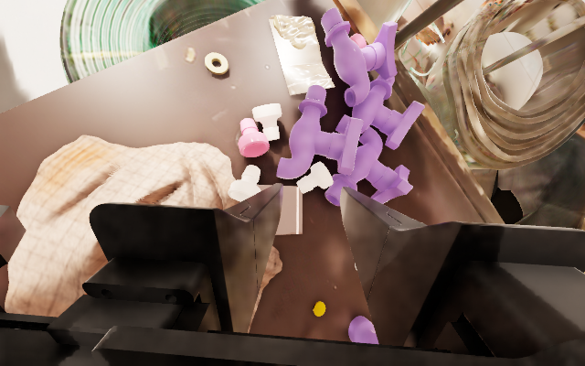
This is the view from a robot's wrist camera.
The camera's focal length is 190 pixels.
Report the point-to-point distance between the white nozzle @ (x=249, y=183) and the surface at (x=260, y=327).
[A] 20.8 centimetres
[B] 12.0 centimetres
[B] 12.0 centimetres
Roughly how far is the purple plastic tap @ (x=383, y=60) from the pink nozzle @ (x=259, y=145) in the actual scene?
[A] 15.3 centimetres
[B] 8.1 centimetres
[A] 15.3 centimetres
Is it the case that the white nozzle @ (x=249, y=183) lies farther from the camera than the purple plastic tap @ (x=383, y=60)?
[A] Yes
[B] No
[B] No
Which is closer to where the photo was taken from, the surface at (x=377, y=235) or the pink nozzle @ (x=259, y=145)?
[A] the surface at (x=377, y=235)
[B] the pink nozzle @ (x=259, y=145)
[A] the surface at (x=377, y=235)
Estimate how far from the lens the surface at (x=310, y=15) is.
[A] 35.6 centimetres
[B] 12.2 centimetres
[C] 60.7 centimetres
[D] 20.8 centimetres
[D] 20.8 centimetres
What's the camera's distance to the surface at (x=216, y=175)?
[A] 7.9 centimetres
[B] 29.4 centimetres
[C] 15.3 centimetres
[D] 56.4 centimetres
[C] 15.3 centimetres
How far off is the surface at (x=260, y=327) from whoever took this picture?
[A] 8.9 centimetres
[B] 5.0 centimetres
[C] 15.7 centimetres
[C] 15.7 centimetres
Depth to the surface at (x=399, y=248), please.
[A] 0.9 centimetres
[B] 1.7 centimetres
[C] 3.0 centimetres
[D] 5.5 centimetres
[D] 5.5 centimetres
